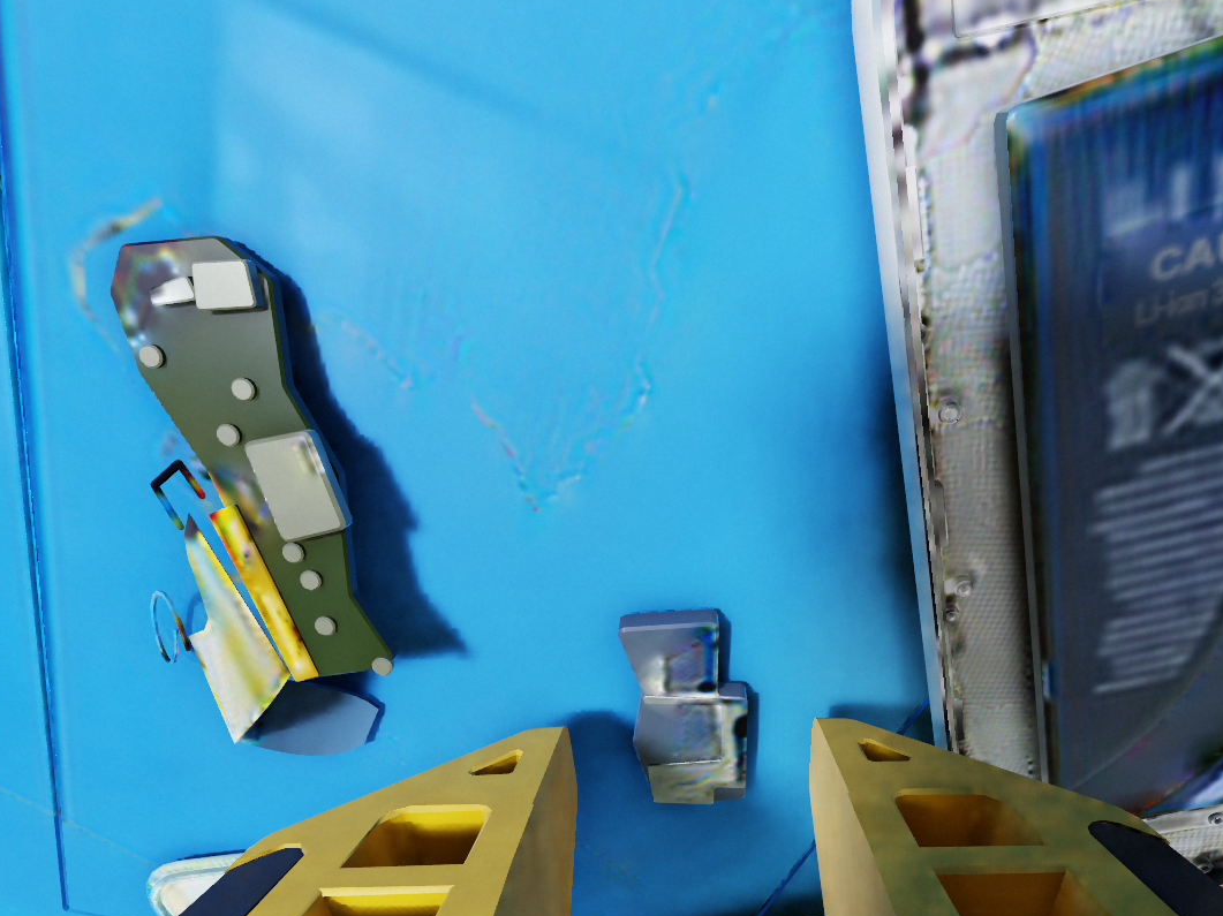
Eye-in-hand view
The camera sees the small grey electronic component at column 708, row 727 at a depth of 9.6cm.
A gripper closing on the small grey electronic component at column 708, row 727 needs an opening of about 1.5cm.
Along the camera's viewing axis, the black phone battery at column 1218, row 439 is 7.1cm out.
In the real scene, the small grey electronic component at column 708, row 727 and the black phone battery at column 1218, row 439 are separated by 6.8cm, point to point.
